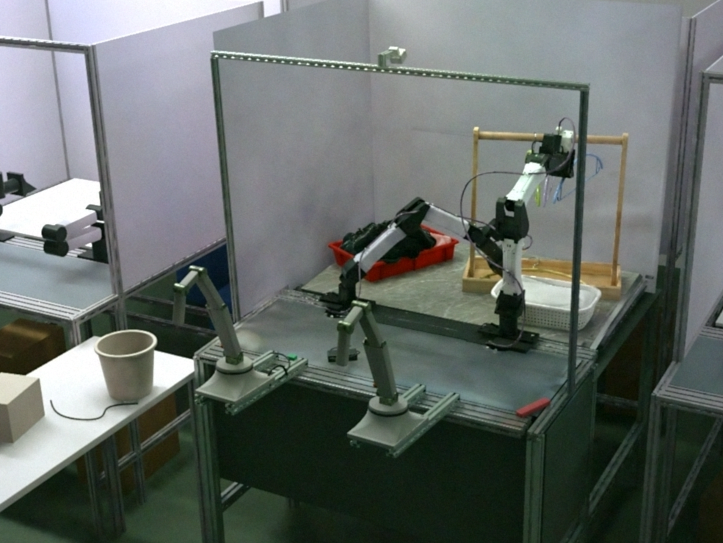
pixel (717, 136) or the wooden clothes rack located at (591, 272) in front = pixel (717, 136)
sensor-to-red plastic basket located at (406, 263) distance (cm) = 426
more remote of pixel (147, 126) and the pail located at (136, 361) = pixel (147, 126)
